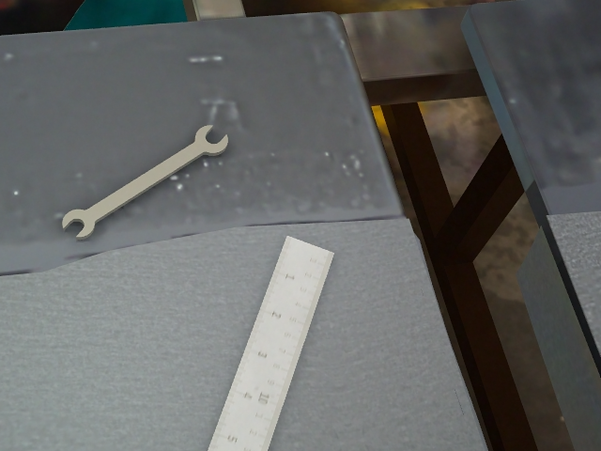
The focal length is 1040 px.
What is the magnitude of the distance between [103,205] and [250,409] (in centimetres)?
14.5

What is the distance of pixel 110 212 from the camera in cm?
59.5

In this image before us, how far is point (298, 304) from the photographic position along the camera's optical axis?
589 mm

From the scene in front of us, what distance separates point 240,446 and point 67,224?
0.523ft

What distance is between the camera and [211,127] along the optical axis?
633mm

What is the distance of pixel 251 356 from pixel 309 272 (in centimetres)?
6.4

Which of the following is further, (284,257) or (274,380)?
(284,257)

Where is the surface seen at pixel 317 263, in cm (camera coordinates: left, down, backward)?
(-1.0, 2.2, -60.4)

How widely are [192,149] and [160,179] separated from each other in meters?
0.029

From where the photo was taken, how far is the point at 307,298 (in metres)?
0.592

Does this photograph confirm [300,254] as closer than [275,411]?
No

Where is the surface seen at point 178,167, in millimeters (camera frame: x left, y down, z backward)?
(72, -34, -615)

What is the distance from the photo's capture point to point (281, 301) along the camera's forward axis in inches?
23.16

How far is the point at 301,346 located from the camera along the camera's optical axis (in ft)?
1.894

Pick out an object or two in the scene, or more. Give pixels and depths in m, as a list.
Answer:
- small wrench [170,168]: 0.614 m
- white ruler [289,290]: 0.592 m

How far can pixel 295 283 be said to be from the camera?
1.953 ft

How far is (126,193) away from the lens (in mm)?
601
